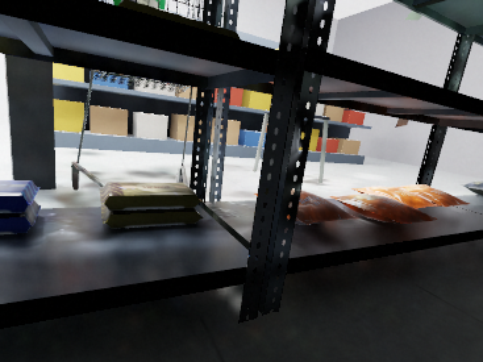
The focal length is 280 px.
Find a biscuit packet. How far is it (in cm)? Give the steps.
Location: (141, 199)
Edge pixels: (100, 196), (197, 196)
Size in the image = 197 − 100 = 97 px
Real size ≈ 21.1 cm
Distance = focal length × real size / size in the image = 280 × 21.1 / 97 = 60.9 cm
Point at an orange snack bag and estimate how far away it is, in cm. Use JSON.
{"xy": [387, 213], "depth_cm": 80.2}
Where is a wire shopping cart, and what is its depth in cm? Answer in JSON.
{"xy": [75, 170], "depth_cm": 116.7}
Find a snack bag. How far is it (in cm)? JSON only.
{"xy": [479, 187], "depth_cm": 157.3}
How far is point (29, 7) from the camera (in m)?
0.289
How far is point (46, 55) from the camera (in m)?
0.602
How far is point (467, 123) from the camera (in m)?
1.207
